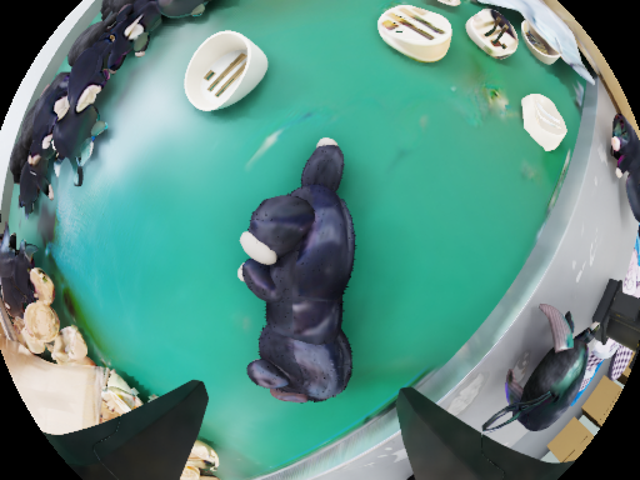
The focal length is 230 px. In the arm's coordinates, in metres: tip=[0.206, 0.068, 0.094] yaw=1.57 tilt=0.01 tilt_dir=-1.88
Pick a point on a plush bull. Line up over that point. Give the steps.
Plush bull: pixel (83, 134)
Spot straight below the gripper: (306, 342)
Gap right in the picture ≈ -0.208 m
Gap up in the picture ≈ 0.146 m
Picture right, in the arm's axes = (cos(yaw), sin(yaw)) = (cos(1.57), sin(1.57)) = (0.001, 1.000)
Picture up, in the arm's axes = (-sin(yaw), cos(yaw)) = (-1.000, 0.001)
Move = gap right × picture right + gap up × picture up = -0.208 × (0.001, 1.000) + 0.146 × (-1.000, 0.001) = (-0.146, -0.208) m
New position = tip + move = (0.206, 0.068) + (-0.146, -0.208) = (0.060, -0.140) m
Distance to move = √((-0.146)² + (-0.208)²) = 0.254 m
Lined up before the move (within 0.02 m)? 0.254 ≥ 0.02, so no
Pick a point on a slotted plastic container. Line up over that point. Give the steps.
Slotted plastic container: pixel (250, 61)
Spot straight below the gripper: (306, 342)
Gap right in the picture ≈ -0.035 m
Gap up in the picture ≈ 0.158 m
Picture right, in the arm's axes = (cos(yaw), sin(yaw)) = (cos(1.57), sin(1.57)) = (0.001, 1.000)
Picture up, in the arm's axes = (-sin(yaw), cos(yaw)) = (-1.000, 0.001)
Move = gap right × picture right + gap up × picture up = -0.035 × (0.001, 1.000) + 0.158 × (-1.000, 0.001) = (-0.158, -0.035) m
New position = tip + move = (0.206, 0.068) + (-0.158, -0.035) = (0.048, 0.033) m
Distance to move = √((-0.158)² + (-0.035)²) = 0.162 m
Lined up before the move (within 0.02 m)? 0.162 ≥ 0.02, so no
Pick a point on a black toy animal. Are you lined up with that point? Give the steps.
Black toy animal: pixel (311, 280)
Spot straight below the gripper: (306, 342)
Gap right in the picture ≈ 0.003 m
Gap up in the picture ≈ 0.035 m
Picture right, in the arm's axes = (cos(yaw), sin(yaw)) = (cos(1.57), sin(1.57)) = (0.001, 1.000)
Picture up, in the arm's axes = (-sin(yaw), cos(yaw)) = (-1.000, 0.001)
Move = gap right × picture right + gap up × picture up = 0.003 × (0.001, 1.000) + 0.035 × (-1.000, 0.001) = (-0.035, 0.003) m
New position = tip + move = (0.206, 0.068) + (-0.035, 0.003) = (0.171, 0.071) m
Distance to move = √((-0.035)² + 0.003²) = 0.035 m
Lined up (within 0.02 m)? 0.035 ≥ 0.02, so no
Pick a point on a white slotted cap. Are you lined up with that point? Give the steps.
White slotted cap: pixel (474, 31)
Spot straight below the gripper: (306, 342)
Gap right in the picture ≈ 0.141 m
Gap up in the picture ≈ 0.232 m
Picture right, in the arm's axes = (cos(yaw), sin(yaw)) = (cos(1.57), sin(1.57)) = (0.001, 1.000)
Picture up, in the arm's axes = (-sin(yaw), cos(yaw)) = (-1.000, 0.001)
Move = gap right × picture right + gap up × picture up = 0.141 × (0.001, 1.000) + 0.232 × (-1.000, 0.001) = (-0.232, 0.141) m
New position = tip + move = (0.206, 0.068) + (-0.232, 0.141) = (-0.026, 0.209) m
Distance to move = √((-0.232)² + 0.141²) = 0.271 m
Lined up (within 0.02 m)? 0.271 ≥ 0.02, so no
